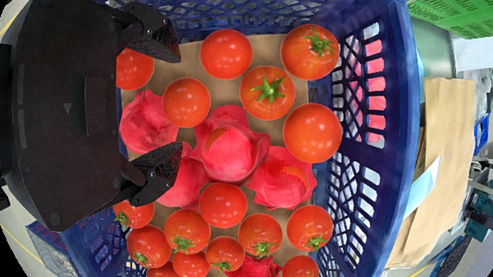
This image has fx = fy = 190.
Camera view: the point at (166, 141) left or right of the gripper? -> Left.
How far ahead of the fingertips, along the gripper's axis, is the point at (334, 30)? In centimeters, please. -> 4.3 centimeters.
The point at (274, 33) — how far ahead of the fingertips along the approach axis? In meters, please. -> 0.066 meters.
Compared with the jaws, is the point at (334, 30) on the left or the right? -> Right.
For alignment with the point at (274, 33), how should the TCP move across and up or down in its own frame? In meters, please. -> Right 0.101 meters, up 0.095 meters.
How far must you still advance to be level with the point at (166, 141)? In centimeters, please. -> 2.3 centimeters.
